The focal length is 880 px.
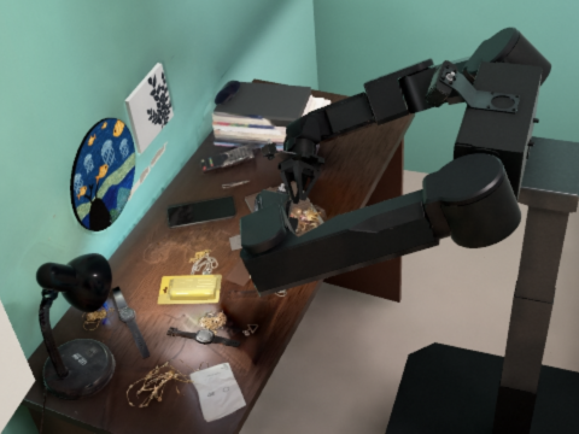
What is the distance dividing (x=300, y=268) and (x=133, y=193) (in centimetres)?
77.5

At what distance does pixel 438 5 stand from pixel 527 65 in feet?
4.433

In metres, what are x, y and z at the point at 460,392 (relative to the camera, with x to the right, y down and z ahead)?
(0.452, 0.466, 2.336)

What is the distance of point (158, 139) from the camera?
2201 millimetres

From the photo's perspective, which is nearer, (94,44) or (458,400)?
(94,44)

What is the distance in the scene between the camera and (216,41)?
2396 millimetres

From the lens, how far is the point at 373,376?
105.69 inches

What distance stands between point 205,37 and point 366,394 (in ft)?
3.775

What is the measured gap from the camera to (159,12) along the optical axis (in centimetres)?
208.0

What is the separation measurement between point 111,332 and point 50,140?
1.420ft

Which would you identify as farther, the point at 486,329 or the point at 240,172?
the point at 486,329

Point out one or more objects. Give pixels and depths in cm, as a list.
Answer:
- black smartphone [181, 216]: 213.4 cm
- book [292, 98]: 233.0 cm
- black desk lamp [69, 371]: 177.1 cm
- white paper [216, 398]: 172.3 cm

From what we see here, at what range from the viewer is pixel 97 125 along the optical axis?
1.914 m

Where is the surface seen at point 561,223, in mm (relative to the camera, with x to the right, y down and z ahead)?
(485, 12, 1576)

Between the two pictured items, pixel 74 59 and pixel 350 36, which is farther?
pixel 350 36

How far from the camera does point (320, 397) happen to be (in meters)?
2.642

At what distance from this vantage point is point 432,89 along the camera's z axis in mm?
1507

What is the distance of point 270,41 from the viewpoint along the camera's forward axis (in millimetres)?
2755
